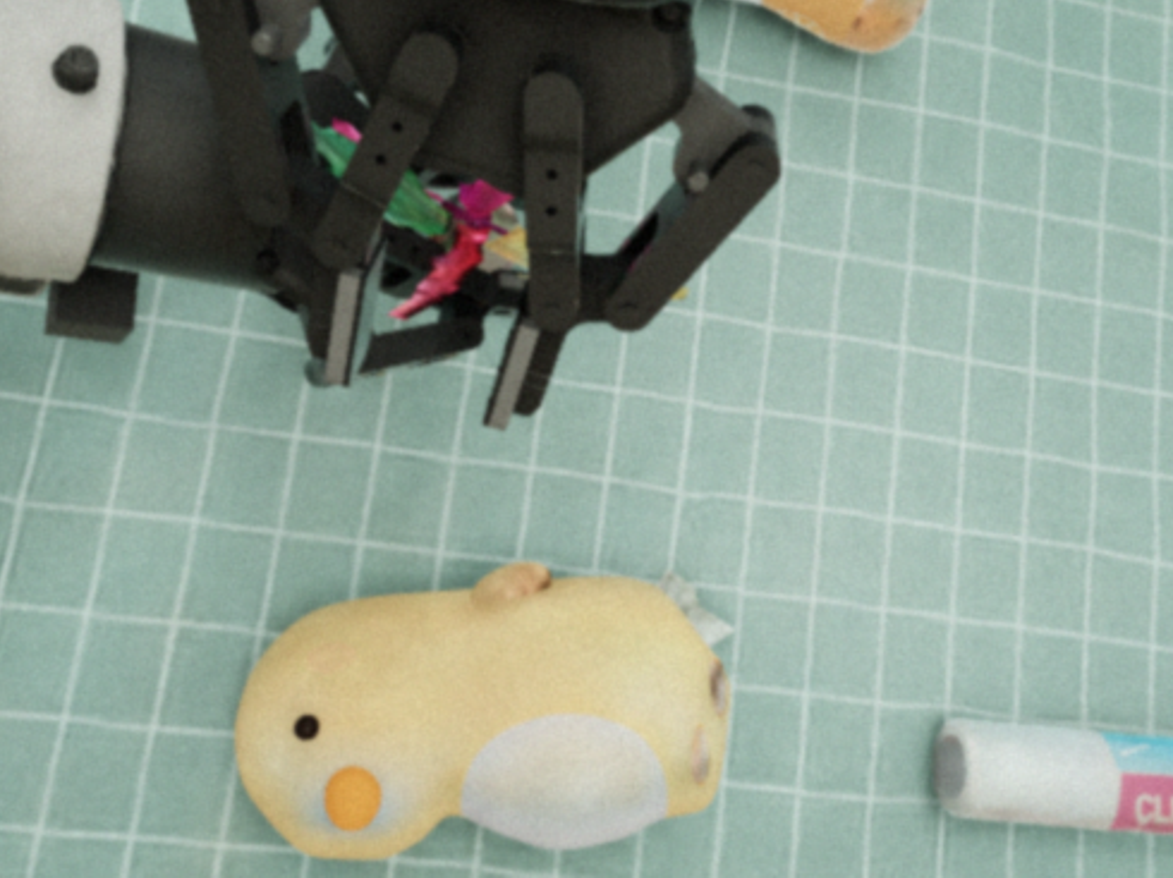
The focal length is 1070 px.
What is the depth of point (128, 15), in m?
0.545
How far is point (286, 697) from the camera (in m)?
0.421
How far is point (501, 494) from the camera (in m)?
0.530
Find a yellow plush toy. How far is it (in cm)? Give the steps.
Pixel: (475, 711)
Endpoints: (237, 721), (729, 696)
Size in the image = sqrt((729 - 237)^2 + (721 - 696)^2) = 493 px
Physical size: about 20.1 cm
Depth = focal length * physical size / size in the image = 1070 * 20.1 / 493 = 43.6 cm
